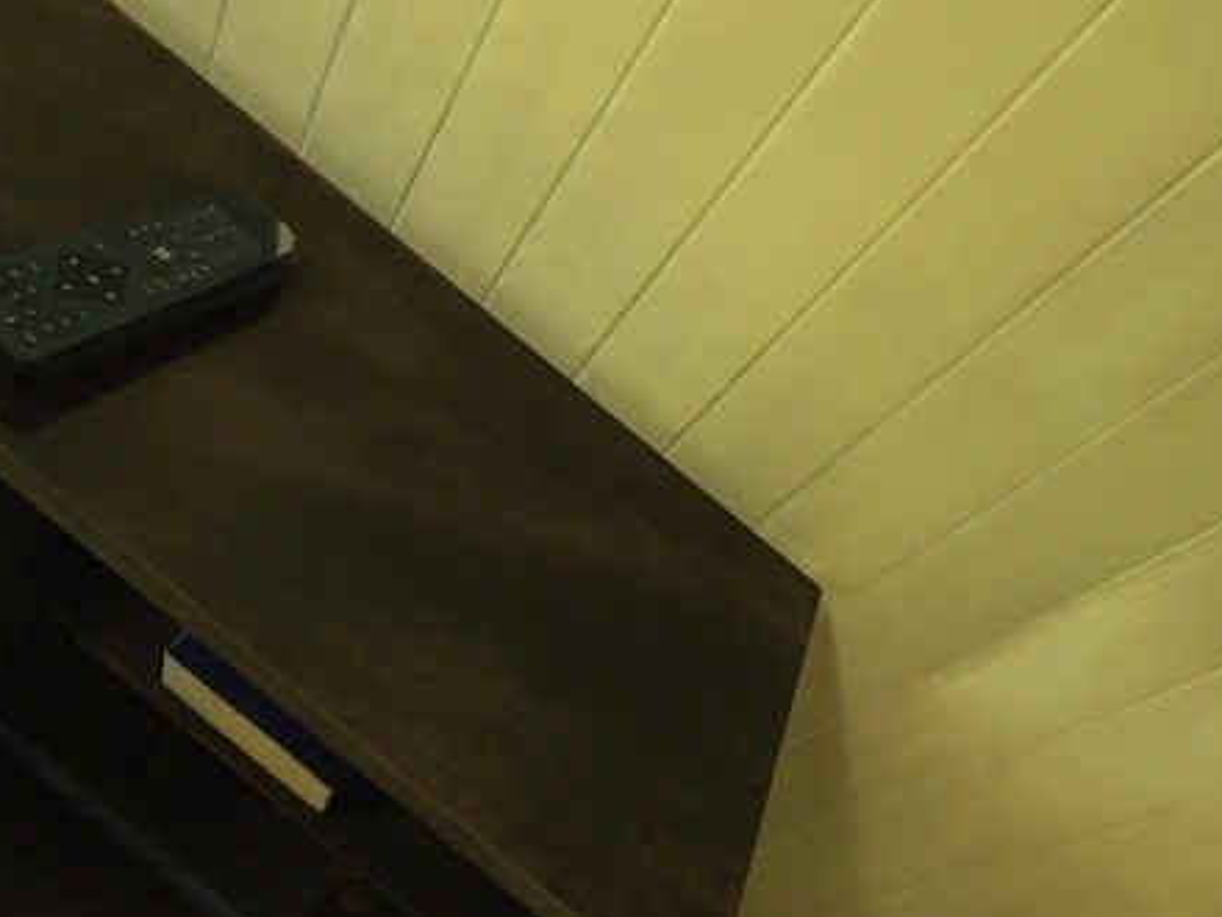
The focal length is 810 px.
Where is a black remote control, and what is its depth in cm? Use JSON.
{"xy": [106, 301], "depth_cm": 36.9}
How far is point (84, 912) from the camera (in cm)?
45.0
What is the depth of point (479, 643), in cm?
39.2
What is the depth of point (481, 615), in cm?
40.2
